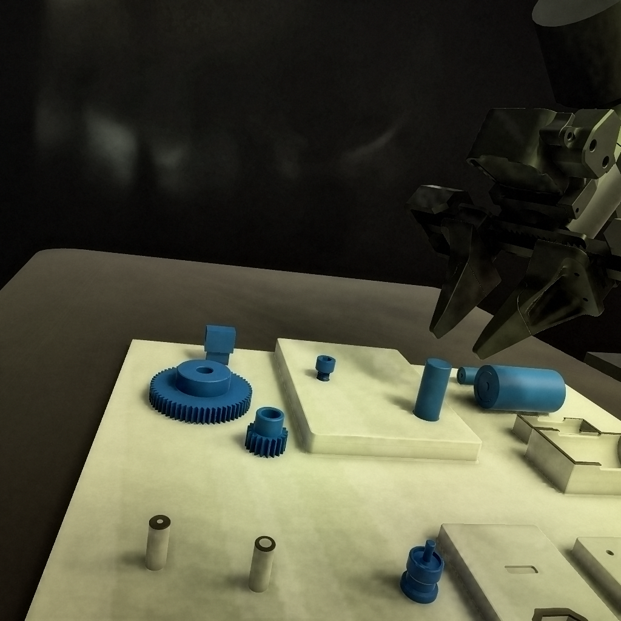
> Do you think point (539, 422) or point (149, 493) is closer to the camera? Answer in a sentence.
Checking point (539, 422) against point (149, 493), the one with less depth is point (149, 493).
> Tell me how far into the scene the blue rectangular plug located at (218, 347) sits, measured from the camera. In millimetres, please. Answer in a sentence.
From the viewpoint of this photo, the blue rectangular plug located at (218, 347) is 376 mm away.
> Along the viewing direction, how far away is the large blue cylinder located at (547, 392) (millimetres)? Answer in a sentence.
The large blue cylinder located at (547, 392) sits 382 mm from the camera.
